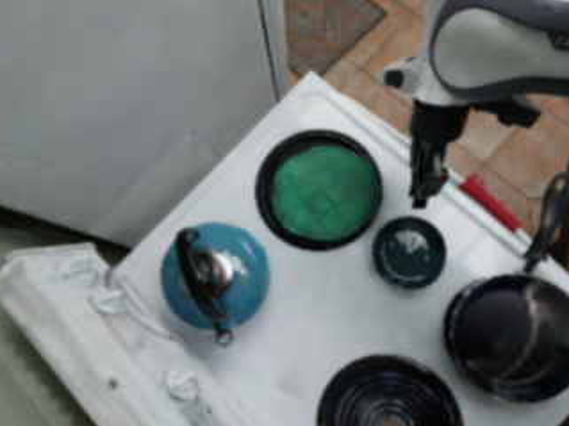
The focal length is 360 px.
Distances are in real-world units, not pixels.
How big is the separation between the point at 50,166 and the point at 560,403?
3.310 feet

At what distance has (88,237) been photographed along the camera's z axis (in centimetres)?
107.2

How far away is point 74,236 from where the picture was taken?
1.001m

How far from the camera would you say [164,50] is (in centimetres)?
74.3

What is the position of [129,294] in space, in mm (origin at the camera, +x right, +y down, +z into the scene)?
(-252, 135, 555)

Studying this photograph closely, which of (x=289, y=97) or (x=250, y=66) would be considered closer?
(x=289, y=97)

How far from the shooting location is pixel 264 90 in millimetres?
1129

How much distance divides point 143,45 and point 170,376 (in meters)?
0.590

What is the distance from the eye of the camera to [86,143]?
0.734 metres

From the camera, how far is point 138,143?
85.2 cm

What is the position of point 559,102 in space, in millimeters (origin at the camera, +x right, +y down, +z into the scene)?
(1178, -459, 1674)

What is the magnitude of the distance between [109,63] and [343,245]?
0.535 m

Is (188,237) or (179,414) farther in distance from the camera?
(188,237)

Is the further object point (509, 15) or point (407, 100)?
point (407, 100)

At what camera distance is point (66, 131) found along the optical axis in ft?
2.232

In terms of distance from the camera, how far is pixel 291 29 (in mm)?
1894

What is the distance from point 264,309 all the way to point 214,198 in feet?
0.799
